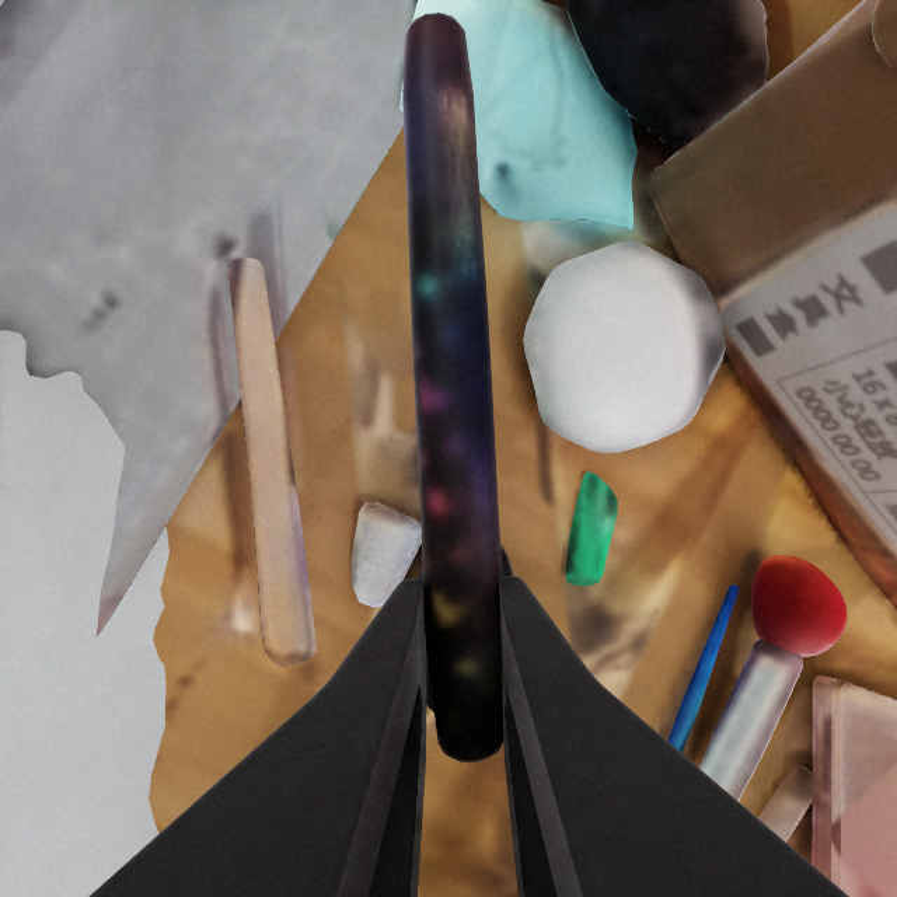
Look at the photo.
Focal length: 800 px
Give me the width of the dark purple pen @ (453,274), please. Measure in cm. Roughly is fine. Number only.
1
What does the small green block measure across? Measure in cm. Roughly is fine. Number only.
1
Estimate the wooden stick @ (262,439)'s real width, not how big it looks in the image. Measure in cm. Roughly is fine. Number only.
1
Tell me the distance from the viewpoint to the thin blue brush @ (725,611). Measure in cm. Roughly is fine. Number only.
22
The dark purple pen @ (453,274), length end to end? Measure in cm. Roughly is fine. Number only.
11
